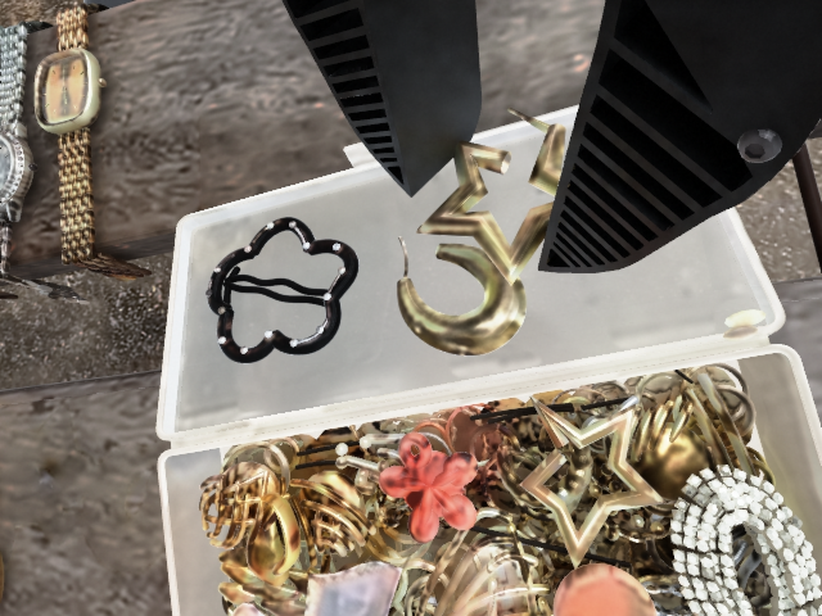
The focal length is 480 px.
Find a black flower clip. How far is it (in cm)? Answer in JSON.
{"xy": [213, 293], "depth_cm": 14.2}
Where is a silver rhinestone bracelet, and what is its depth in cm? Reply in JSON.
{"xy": [777, 538], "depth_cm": 10.0}
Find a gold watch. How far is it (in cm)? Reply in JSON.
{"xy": [69, 109], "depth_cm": 17.5}
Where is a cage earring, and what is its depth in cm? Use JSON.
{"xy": [235, 488], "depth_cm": 12.8}
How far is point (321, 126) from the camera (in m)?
0.157
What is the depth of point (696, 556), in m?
0.105
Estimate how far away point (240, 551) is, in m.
0.132
